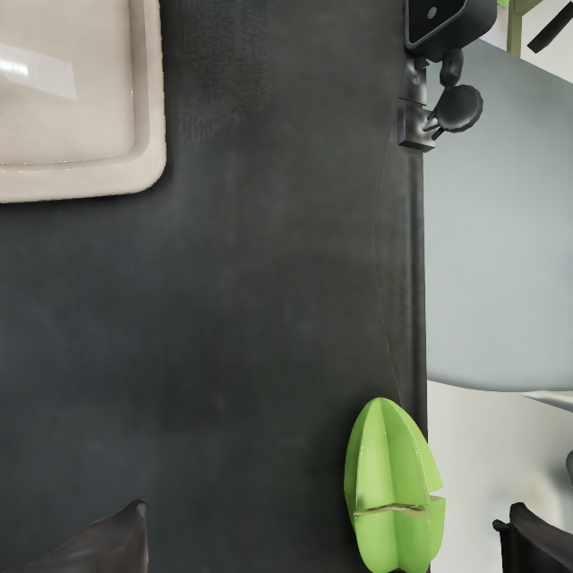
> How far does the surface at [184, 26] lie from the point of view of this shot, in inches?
8.3 inches
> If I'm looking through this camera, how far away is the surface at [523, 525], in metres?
0.071 metres
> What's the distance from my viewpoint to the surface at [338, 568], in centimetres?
21.4 centimetres
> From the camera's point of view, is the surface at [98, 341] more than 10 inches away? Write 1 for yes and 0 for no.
0
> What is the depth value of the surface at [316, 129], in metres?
0.236 metres
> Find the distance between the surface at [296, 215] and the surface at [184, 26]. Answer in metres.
0.109 metres
